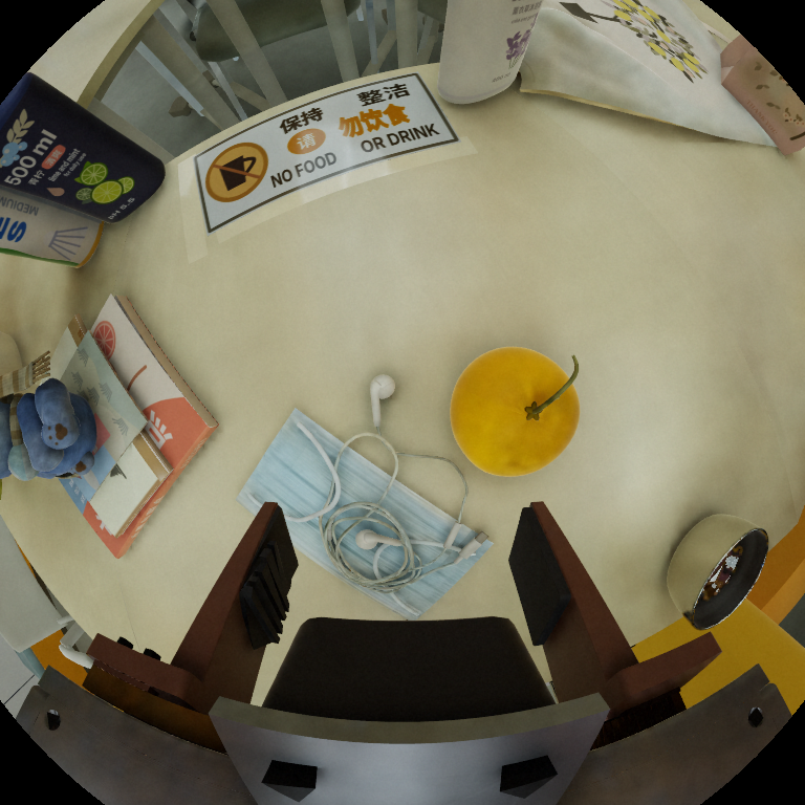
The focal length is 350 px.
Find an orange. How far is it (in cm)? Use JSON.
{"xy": [514, 387], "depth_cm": 16.2}
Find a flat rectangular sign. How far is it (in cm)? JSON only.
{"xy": [392, 133], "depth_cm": 20.0}
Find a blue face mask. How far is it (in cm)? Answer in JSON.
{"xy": [295, 472], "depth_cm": 23.2}
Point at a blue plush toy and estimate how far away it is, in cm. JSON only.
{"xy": [43, 420], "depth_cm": 14.1}
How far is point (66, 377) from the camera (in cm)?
20.1
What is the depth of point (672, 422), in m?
0.223
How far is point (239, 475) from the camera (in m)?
0.237
